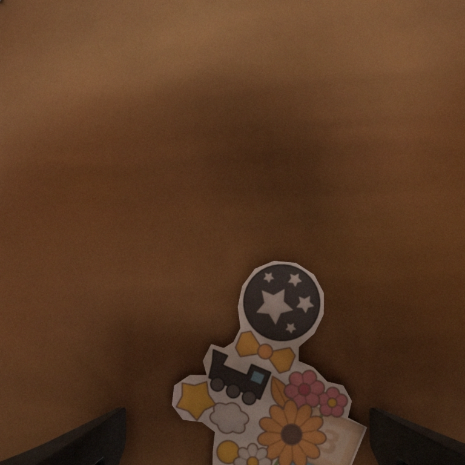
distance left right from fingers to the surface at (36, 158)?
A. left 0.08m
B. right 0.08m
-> A. left 0.08m
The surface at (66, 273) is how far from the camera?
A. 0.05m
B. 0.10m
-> B. 0.10m
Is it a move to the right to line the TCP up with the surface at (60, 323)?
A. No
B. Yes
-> A. No
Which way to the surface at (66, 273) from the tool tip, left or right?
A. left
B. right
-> A. left
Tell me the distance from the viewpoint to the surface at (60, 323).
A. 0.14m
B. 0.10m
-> B. 0.10m
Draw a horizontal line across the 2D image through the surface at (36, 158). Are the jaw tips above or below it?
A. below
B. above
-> A. below
